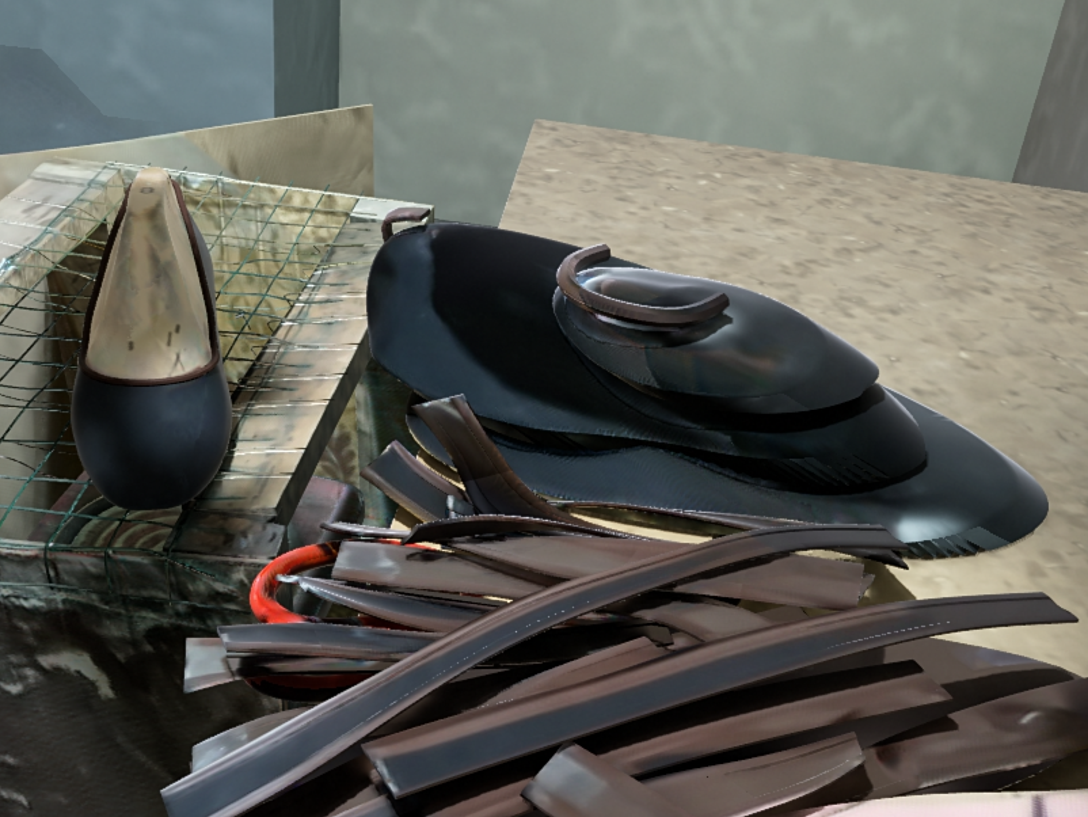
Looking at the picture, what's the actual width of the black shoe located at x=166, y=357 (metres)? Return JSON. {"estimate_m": 0.068}
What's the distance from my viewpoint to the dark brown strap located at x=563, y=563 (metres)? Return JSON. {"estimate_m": 0.453}
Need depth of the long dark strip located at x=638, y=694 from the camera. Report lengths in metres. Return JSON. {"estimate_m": 0.411}
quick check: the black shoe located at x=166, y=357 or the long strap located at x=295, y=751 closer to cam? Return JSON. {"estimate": "long strap"}
